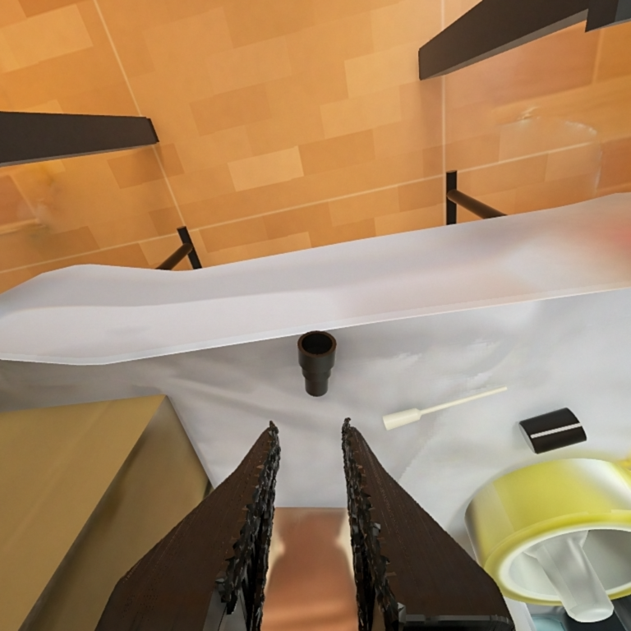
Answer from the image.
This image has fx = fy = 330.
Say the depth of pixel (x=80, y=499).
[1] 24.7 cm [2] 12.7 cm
2
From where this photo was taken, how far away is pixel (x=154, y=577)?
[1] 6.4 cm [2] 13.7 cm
1
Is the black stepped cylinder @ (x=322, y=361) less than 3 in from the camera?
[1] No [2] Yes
1
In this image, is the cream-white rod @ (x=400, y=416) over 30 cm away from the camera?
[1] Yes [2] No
2
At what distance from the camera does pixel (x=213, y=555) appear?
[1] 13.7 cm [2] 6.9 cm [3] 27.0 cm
2
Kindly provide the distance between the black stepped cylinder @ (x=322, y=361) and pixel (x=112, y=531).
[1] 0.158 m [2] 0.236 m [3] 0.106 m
3
